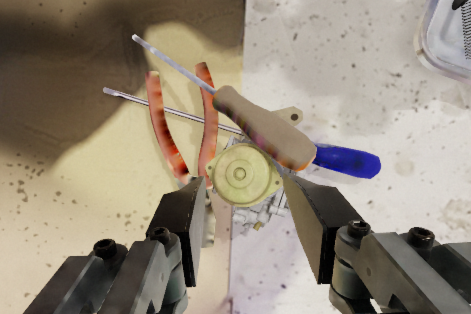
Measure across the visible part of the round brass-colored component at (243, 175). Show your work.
Actual size ≈ 5.0 cm
Edge pixels: (226, 148), (260, 201)
Apparent size = √((260 - 226)² + (201 - 148)²) = 63 px
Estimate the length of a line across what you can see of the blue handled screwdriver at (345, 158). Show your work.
Actual size ≈ 2.4 cm
Edge pixels: (343, 172), (347, 148)
Apparent size = √((347 - 343)² + (172 - 148)²) = 24 px
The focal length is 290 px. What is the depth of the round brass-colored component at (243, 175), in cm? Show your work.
Distance from the camera = focal length · actual size / apparent size = 290 · 5.0 / 63 = 23.0 cm
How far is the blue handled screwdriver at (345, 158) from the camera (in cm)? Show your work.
Distance from the camera = focal length · actual size / apparent size = 290 · 2.4 / 24 = 29.0 cm
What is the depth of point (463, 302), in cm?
4.3
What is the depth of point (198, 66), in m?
0.279
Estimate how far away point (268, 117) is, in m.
0.215
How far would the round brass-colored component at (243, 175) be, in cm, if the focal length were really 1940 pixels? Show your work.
Distance from the camera = focal length · actual size / apparent size = 1940 · 5.0 / 63 = 154.0 cm
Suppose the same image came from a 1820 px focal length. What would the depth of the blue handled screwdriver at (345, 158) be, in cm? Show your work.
Distance from the camera = focal length · actual size / apparent size = 1820 · 2.4 / 24 = 182.0 cm
